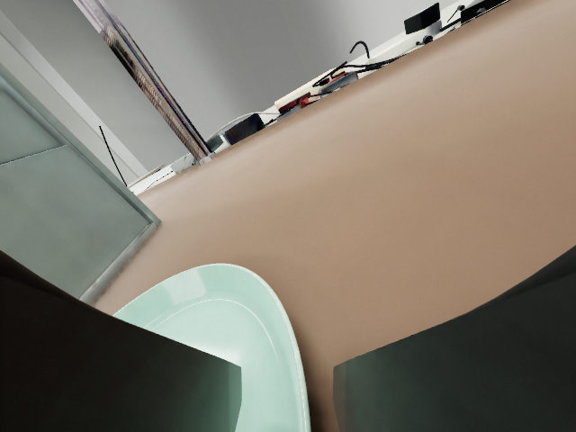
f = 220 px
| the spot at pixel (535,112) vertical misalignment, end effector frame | 11.4 centimeters up |
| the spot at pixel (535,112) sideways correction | 16.0 centimeters right |
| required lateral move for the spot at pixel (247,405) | left |
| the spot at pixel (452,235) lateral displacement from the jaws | 7.7 centimeters right |
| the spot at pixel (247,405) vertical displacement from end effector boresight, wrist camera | 2.3 centimeters down |
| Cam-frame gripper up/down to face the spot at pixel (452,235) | up |
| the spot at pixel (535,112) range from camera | 14.0 centimeters |
